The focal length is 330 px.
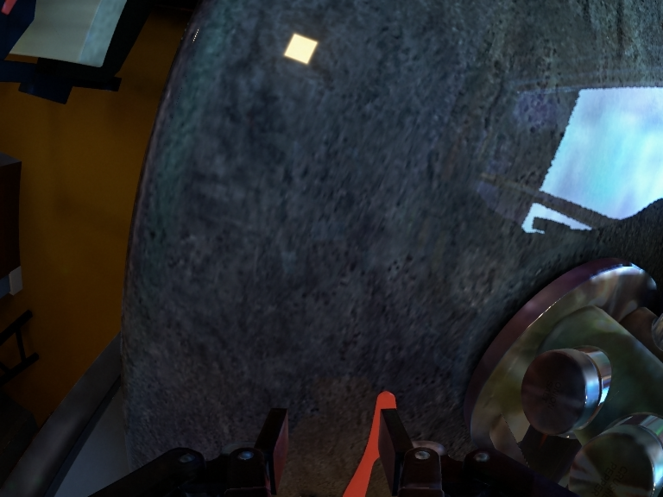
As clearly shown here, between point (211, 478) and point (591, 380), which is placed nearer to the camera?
point (211, 478)

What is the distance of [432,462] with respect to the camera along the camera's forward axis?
81mm

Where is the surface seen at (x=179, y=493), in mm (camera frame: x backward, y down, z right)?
(-80, 83, -51)

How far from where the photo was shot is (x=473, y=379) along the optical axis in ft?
0.635

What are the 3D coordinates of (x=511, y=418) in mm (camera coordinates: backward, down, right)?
(-194, 126, 133)

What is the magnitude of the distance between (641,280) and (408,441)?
0.674ft

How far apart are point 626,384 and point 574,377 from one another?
0.033m

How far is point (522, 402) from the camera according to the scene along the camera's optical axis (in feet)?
0.465

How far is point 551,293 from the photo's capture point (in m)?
0.166

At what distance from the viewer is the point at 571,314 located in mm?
161

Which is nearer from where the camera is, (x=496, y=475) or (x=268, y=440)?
(x=496, y=475)

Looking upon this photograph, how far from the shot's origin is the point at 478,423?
193mm

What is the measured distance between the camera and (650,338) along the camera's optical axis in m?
0.139

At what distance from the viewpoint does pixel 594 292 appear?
0.518 ft

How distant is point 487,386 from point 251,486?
16.5 centimetres

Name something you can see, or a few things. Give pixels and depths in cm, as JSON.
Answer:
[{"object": "spice jar", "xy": [571, 384], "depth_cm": 11.5}]

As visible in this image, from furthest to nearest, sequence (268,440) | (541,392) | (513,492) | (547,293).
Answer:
1. (547,293)
2. (541,392)
3. (268,440)
4. (513,492)

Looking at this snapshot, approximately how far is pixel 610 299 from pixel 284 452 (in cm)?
21.6
